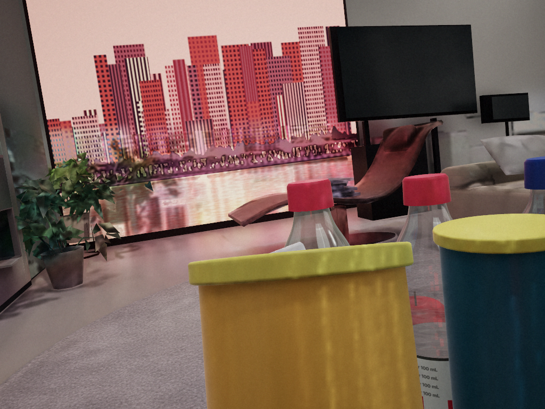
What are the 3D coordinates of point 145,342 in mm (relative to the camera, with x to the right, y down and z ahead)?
(-474, 513, 1683)

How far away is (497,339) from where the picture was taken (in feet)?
0.725

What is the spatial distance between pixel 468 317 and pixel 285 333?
0.154 meters

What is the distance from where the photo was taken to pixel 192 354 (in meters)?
1.521

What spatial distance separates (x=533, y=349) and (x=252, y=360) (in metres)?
0.166

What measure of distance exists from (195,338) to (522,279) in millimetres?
1572

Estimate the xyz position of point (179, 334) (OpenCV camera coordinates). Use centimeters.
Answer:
(-35.5, 49.4, 172.1)

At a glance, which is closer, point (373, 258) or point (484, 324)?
point (373, 258)

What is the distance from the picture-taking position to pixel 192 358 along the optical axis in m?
1.492

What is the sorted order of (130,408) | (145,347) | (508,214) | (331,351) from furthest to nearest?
(145,347), (130,408), (508,214), (331,351)

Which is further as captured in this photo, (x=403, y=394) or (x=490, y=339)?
(x=490, y=339)

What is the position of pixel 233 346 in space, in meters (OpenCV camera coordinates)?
(-0.010, 0.038, 0.119)

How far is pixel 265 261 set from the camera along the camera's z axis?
0.114 m

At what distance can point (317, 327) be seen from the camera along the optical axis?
113 mm

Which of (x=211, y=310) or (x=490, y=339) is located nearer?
(x=211, y=310)

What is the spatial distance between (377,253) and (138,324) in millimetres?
1940

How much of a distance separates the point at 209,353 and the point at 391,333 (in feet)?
0.167

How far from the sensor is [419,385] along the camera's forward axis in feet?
0.427

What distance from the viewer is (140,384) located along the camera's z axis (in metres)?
1.354

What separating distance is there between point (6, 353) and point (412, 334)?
2.031 metres

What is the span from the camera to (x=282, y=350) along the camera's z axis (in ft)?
0.371

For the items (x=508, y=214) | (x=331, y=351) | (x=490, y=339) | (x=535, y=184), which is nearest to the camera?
(x=331, y=351)

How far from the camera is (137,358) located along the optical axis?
154.7cm
